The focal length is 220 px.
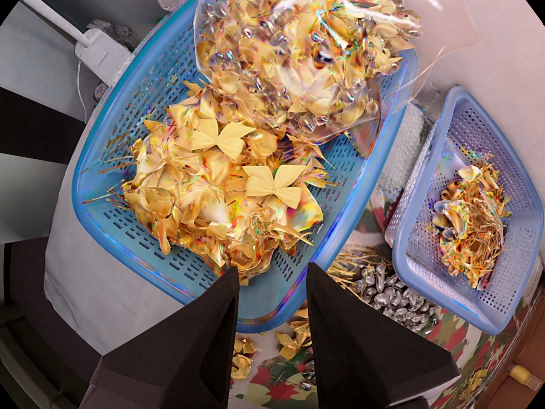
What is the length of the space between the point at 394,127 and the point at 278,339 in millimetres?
220

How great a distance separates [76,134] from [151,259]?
18.99 inches

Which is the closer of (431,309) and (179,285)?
(179,285)

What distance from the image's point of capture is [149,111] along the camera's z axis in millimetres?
168

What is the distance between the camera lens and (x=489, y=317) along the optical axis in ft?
0.570

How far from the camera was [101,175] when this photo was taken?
0.531 ft

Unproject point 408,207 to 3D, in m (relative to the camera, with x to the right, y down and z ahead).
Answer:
(0.099, 0.002, 0.143)

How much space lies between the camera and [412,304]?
19.4 cm

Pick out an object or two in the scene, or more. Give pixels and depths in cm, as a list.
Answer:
- small light blue basket (449, 155): 20.5 cm
- yellow bow (210, 131): 14.9 cm

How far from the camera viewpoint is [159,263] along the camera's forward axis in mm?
144

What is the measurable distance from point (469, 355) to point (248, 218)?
44.2 cm

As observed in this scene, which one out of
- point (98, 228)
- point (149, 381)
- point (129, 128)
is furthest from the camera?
point (129, 128)

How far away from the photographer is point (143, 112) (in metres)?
0.163

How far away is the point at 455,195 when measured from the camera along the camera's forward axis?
0.565 feet

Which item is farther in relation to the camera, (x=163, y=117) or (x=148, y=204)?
(x=163, y=117)

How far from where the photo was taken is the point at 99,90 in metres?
0.289

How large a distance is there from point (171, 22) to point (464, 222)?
1.049ft

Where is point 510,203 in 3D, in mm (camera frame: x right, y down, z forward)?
(341, -2, 191)
